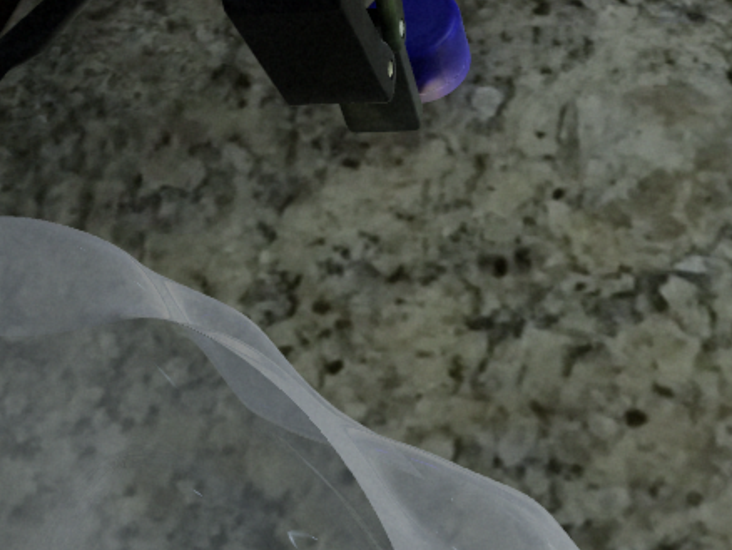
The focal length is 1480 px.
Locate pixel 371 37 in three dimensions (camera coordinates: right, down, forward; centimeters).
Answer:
(0.1, -5.6, 35.3)

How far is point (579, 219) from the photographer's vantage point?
41.2 centimetres

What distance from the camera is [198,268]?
43.0 centimetres

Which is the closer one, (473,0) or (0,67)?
(0,67)

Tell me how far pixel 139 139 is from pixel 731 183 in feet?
0.590

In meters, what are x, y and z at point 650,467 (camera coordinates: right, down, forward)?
(0.071, 0.048, 0.367)

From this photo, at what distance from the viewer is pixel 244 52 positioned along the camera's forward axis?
1.555 ft

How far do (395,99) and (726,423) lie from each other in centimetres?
12.6

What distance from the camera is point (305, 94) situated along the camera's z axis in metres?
0.370

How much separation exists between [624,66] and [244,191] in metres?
0.118

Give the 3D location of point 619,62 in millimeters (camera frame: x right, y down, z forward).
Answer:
(75, -63, 441)

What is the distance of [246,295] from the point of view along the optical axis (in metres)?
0.421

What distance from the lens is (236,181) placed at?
0.445m

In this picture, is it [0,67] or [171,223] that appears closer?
[0,67]

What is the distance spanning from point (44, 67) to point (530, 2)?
159mm

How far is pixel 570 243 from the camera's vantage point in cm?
40.9

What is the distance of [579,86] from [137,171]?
13.6 centimetres

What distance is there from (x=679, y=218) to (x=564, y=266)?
0.034 m

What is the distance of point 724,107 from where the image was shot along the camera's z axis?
42.4 centimetres

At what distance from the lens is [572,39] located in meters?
0.449
